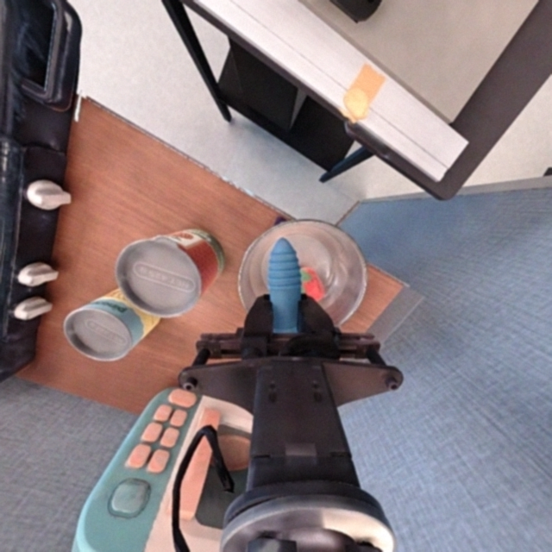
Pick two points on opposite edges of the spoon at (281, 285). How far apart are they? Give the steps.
Physical size ≈ 2.3 cm
Opposite edges: (268, 285), (301, 285)
Size in the image = 301 - 268 = 33 px
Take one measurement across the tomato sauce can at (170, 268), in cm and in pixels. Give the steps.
Physical size ≈ 6.6 cm
Opposite edges: (163, 235), (180, 315)
Size in the image = sqrt((180 - 163)^2 + (315 - 235)^2) = 82 px
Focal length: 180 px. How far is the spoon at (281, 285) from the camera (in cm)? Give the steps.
Distance from the camera = focal length * physical size / size in the image = 180 * 2.3 / 33 = 12.5 cm
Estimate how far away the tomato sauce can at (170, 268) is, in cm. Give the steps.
Distance from the camera = focal length * physical size / size in the image = 180 * 6.6 / 82 = 14.5 cm
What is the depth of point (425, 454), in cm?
20.0
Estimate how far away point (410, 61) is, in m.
0.163
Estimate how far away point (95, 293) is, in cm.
23.5
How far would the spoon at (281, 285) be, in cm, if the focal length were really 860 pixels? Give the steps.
Distance from the camera = focal length * physical size / size in the image = 860 * 2.3 / 33 = 59.9 cm
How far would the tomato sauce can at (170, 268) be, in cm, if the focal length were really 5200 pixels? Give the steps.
Distance from the camera = focal length * physical size / size in the image = 5200 * 6.6 / 82 = 418.5 cm
